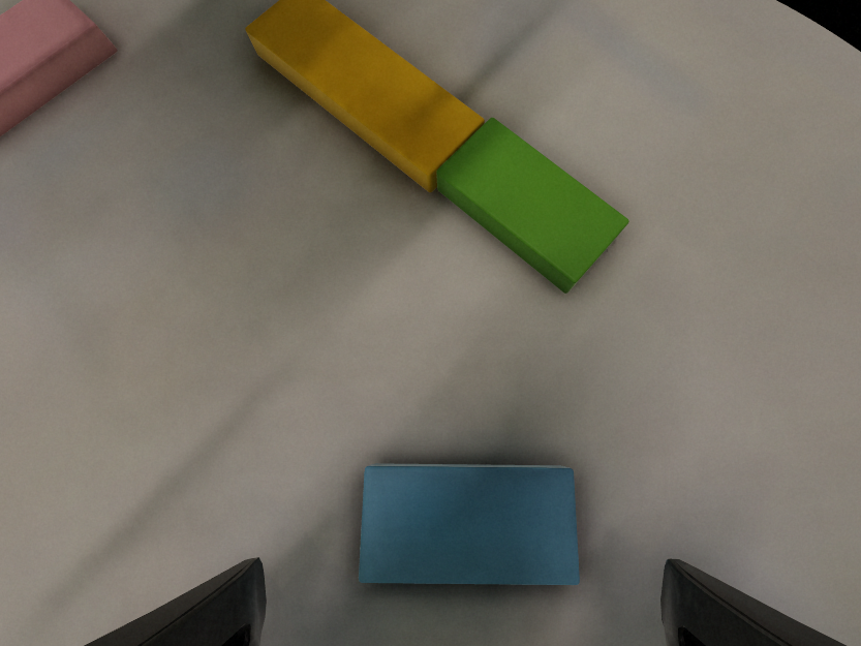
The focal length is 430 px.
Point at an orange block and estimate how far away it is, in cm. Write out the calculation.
Position in the image: (392, 94)
Edge pixels: (334, 116), (387, 46)
Size in the image = sqrt((387 - 334)**2 + (116 - 46)**2) = 88 px
Actual size ~ 3.3 cm
Depth = focal length * actual size / size in the image = 430 * 3.3 / 88 = 16.1 cm
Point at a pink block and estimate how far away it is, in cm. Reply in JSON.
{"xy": [28, 63], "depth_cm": 16.2}
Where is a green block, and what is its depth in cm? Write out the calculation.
Position in the image: (526, 221)
Edge pixels: (461, 146), (598, 257)
Size in the image = sqrt((598 - 461)**2 + (257 - 146)**2) = 176 px
Actual size ~ 6.2 cm
Depth = focal length * actual size / size in the image = 430 * 6.2 / 176 = 15.1 cm
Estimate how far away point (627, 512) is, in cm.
13.7
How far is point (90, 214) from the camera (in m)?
0.161
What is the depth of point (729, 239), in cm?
15.9
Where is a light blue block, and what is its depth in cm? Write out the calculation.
Position in the image: (516, 506)
Edge pixels: (361, 523), (576, 525)
Size in the image = sqrt((576 - 361)**2 + (525 - 523)**2) = 215 px
Actual size ~ 6.2 cm
Depth = focal length * actual size / size in the image = 430 * 6.2 / 215 = 12.4 cm
